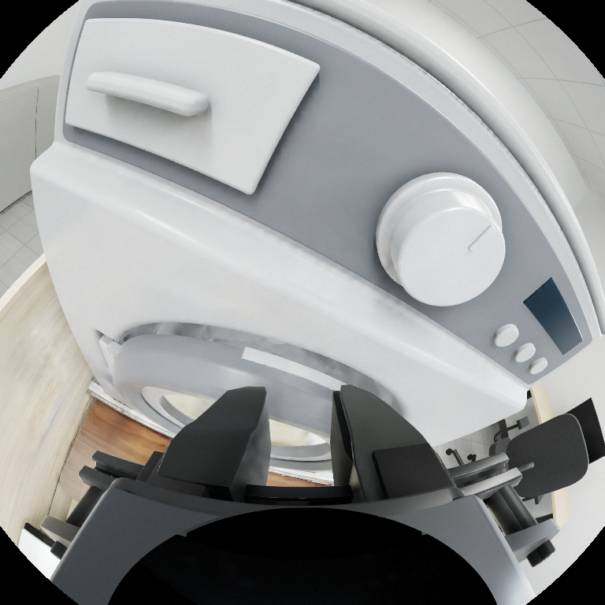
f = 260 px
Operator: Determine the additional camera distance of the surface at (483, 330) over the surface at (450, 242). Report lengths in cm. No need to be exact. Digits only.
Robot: 5
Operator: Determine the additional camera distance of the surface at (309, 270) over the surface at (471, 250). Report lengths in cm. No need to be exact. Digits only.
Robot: 4
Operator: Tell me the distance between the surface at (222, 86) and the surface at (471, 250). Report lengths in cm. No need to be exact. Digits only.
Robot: 9
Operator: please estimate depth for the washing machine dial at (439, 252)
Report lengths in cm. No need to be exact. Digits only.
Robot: 7
